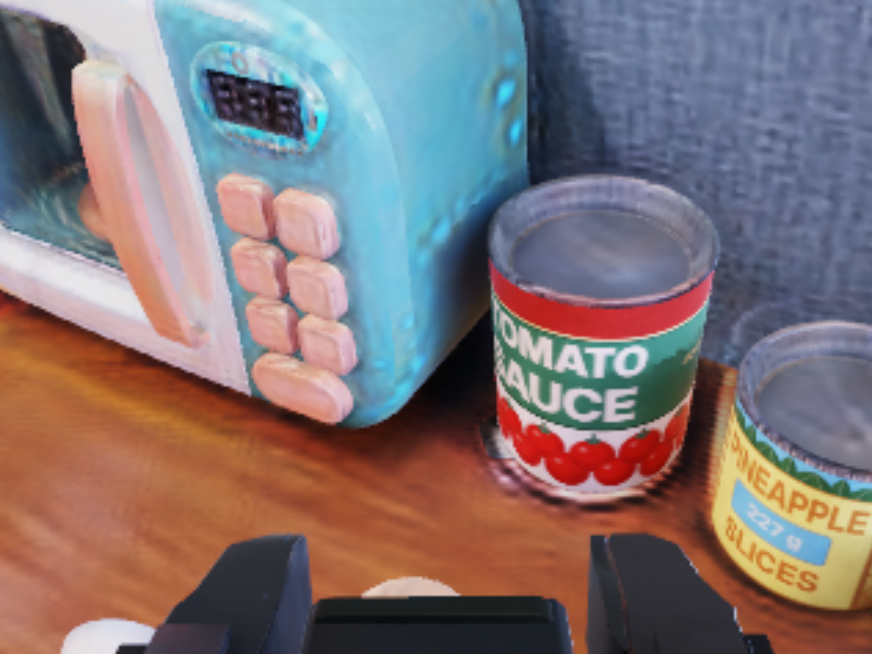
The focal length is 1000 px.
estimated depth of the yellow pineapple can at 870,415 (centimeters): 28.3
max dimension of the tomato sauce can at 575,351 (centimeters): 10.3
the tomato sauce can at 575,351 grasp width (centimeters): 6.4
